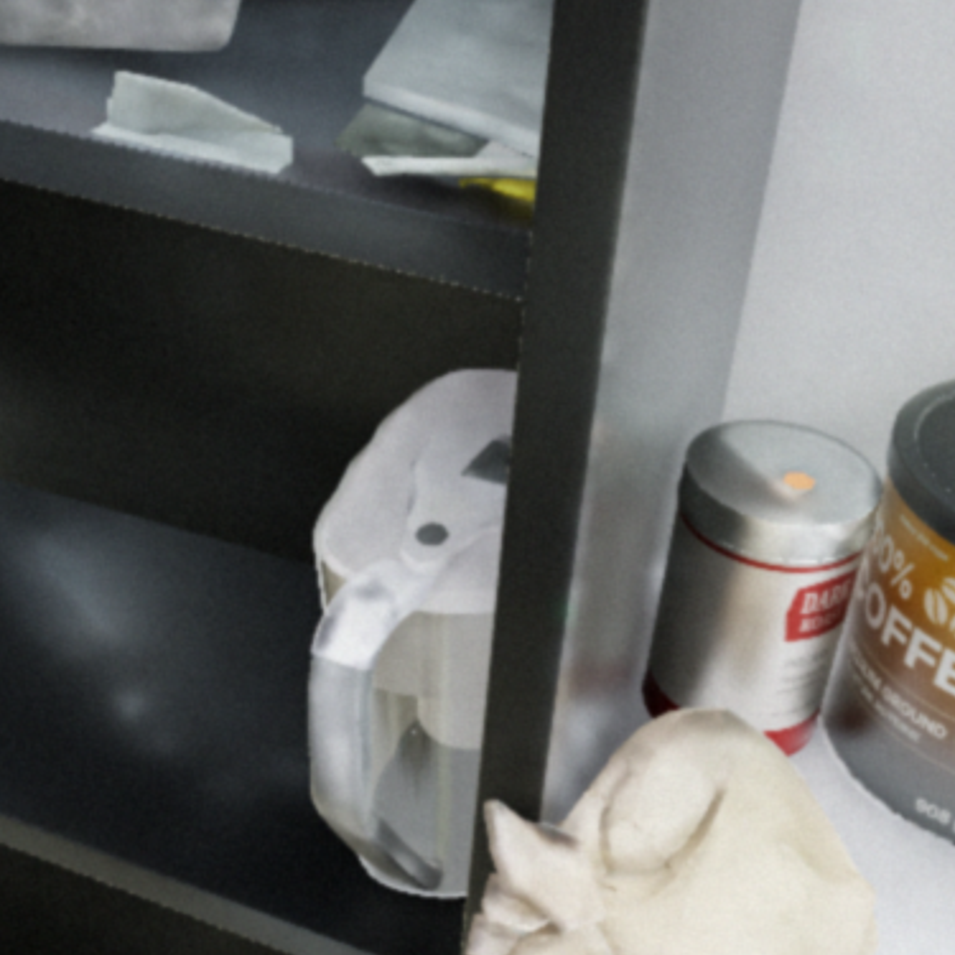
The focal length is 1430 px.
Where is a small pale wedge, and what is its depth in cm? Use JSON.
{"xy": [184, 123], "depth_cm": 53.0}
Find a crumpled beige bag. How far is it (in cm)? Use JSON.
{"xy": [742, 907], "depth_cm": 56.5}
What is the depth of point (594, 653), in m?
0.617
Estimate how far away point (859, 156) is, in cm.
72.3
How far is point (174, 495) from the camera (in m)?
1.029
